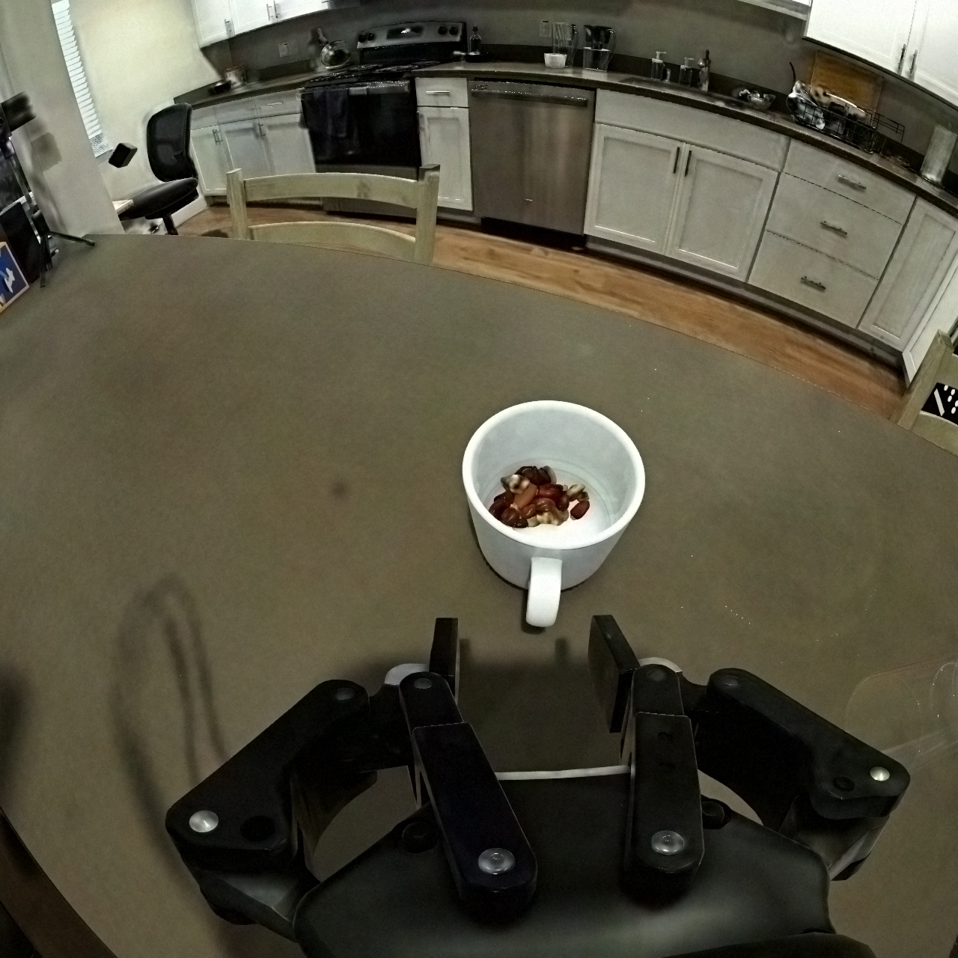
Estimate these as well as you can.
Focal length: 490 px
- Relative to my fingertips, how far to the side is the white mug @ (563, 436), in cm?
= 3.3 to the right
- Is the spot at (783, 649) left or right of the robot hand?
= right
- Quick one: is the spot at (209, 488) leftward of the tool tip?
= Yes.
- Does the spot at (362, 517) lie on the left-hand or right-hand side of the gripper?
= left
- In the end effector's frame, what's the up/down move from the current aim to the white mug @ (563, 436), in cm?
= 5.7 up
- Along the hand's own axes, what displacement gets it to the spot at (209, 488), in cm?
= 21.5 to the left, 1.8 up and 17.3 forward
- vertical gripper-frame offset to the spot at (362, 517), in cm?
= 0.3 up
